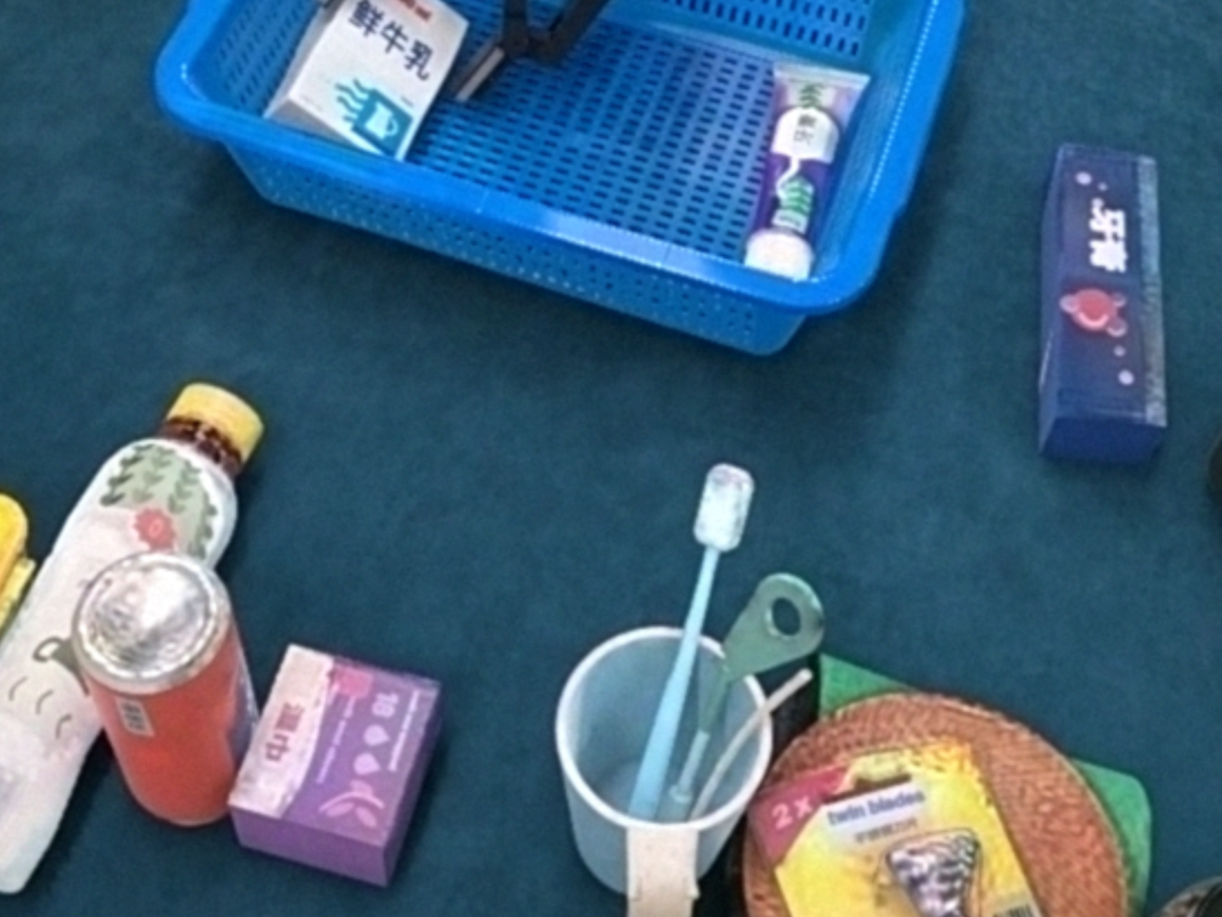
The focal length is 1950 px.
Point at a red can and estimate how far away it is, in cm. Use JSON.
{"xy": [186, 677], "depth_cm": 68.8}
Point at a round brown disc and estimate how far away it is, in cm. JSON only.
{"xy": [1082, 891], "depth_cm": 77.0}
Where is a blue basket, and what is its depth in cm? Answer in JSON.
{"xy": [877, 134], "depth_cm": 96.8}
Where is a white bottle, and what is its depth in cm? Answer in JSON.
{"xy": [3, 822], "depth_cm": 73.9}
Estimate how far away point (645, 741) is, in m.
0.81
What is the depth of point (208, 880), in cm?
78.4
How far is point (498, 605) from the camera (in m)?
0.86
